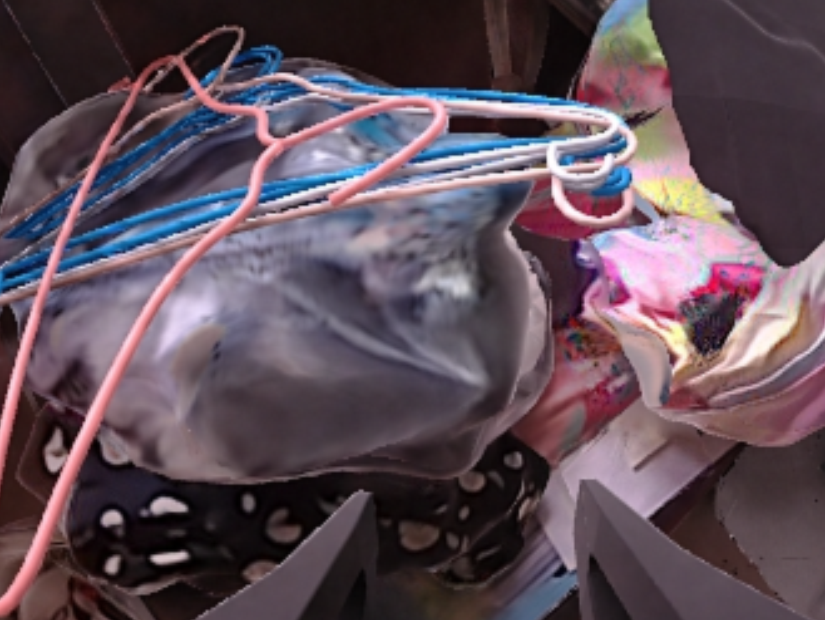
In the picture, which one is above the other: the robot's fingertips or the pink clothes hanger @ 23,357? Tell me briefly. The pink clothes hanger @ 23,357 appears above the robot's fingertips in the picture.
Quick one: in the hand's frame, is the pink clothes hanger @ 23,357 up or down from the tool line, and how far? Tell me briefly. You'd move 0.7 inches down.
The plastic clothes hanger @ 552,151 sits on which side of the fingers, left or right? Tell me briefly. The plastic clothes hanger @ 552,151 lies to the gripper's right.
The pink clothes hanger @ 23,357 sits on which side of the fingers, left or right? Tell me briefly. The pink clothes hanger @ 23,357 lies to the gripper's left.
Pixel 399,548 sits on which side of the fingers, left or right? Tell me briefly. Pixel 399,548 lies to the gripper's left.
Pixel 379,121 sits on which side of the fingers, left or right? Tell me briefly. Pixel 379,121 lies to the gripper's left.
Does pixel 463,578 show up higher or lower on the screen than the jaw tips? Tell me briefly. Pixel 463,578 is lower in the photo.
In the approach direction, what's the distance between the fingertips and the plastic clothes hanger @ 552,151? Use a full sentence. Moving straight along its axis, the tool tip reaches the level of the plastic clothes hanger @ 552,151 after 6.1 inches.
